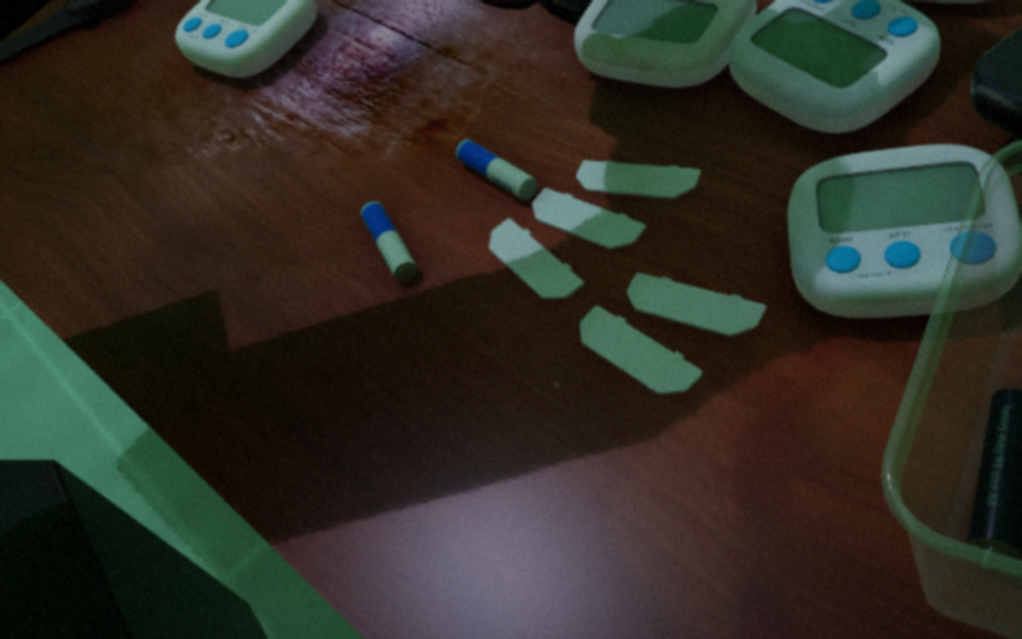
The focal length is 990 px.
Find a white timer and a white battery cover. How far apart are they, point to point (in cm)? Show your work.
White timer: at (792, 47), depth ~ 40.2 cm
White battery cover: at (634, 182), depth ~ 40.7 cm
Gap across the image ~ 8.4 cm
Depth gap = 40.7 - 40.2 = 0.5 cm
Straight-line distance = sqrt(gap across the image**2 + depth gap**2) = sqrt(8.4**2 + 0.5**2) = 8.4 cm
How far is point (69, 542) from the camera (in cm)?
48.0
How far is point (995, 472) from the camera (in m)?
0.281
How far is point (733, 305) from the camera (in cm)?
35.7
